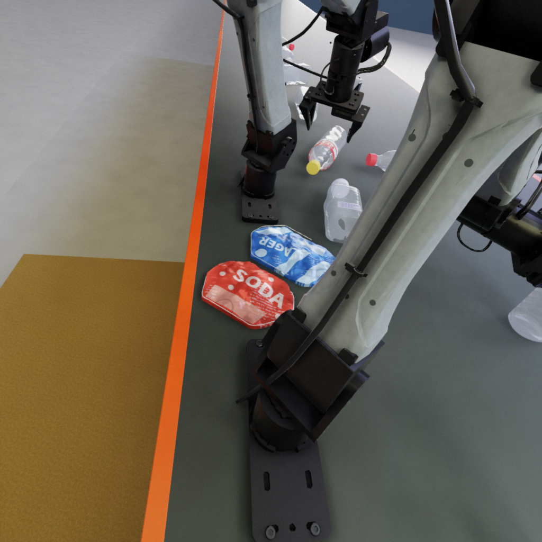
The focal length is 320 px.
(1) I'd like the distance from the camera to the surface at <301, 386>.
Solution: Its depth is about 259 millimeters.
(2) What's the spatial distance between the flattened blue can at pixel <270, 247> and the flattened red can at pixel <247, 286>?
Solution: Straight line: 106 millimeters.
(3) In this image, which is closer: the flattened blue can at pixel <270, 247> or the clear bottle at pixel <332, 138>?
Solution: The flattened blue can, it seems.
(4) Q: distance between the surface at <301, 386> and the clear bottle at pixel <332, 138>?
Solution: Roughly 706 millimeters in a straight line.
